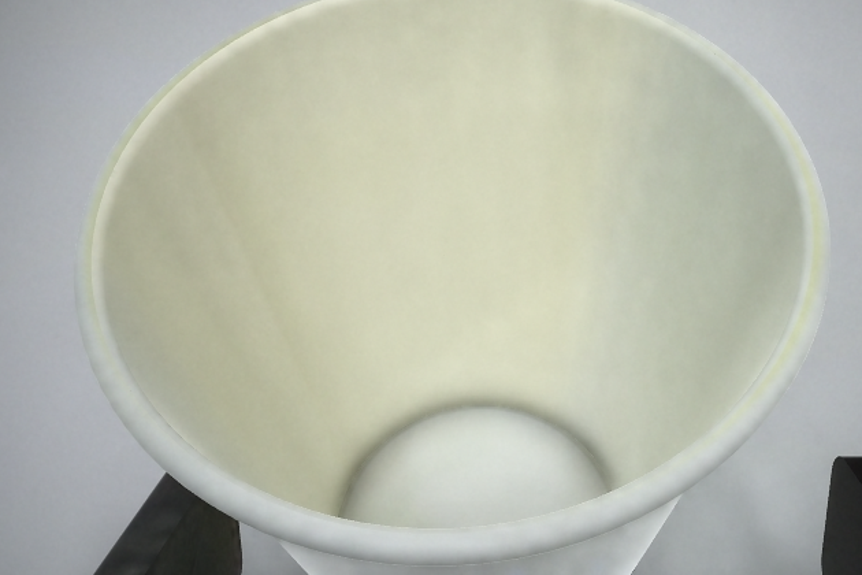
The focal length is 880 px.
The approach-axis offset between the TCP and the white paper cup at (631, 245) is 0.020 meters.
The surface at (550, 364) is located 0.047 meters from the end effector's fingertips.
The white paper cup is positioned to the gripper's right.
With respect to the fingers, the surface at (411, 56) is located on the left.
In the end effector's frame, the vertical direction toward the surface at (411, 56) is up.
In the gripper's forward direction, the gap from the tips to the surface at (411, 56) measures 0.016 meters.
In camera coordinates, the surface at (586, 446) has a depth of 0.195 meters.
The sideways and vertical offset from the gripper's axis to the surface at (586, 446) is 0.012 meters right and 0.022 meters down.
